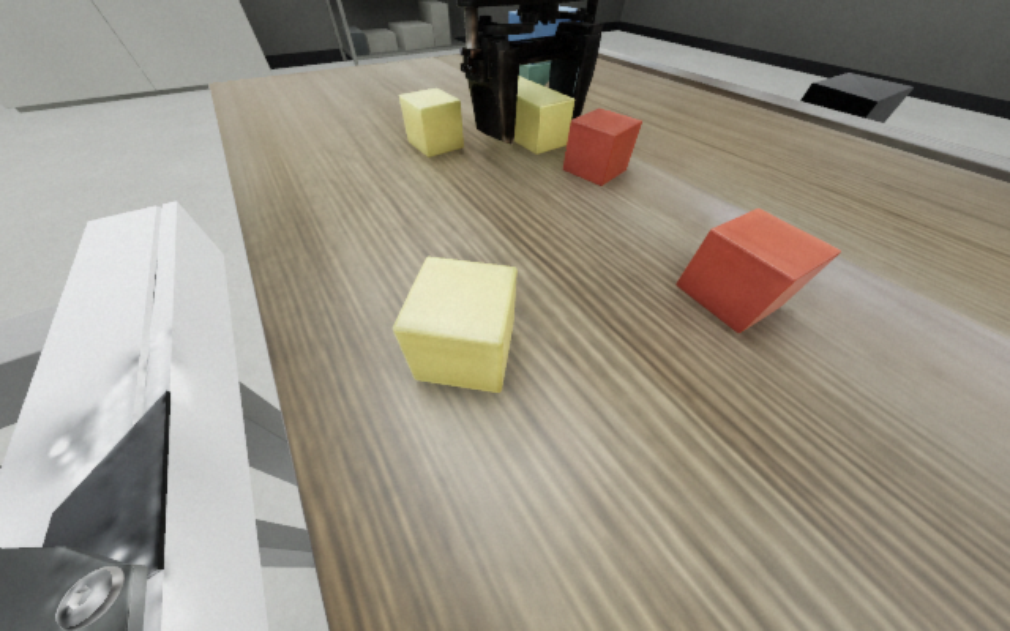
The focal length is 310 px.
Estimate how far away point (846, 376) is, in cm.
10.2
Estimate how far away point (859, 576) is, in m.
0.070
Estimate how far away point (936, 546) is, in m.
0.073
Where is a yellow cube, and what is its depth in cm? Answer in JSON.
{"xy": [477, 321], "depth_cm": 7.8}
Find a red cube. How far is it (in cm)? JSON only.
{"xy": [594, 155], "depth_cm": 17.1}
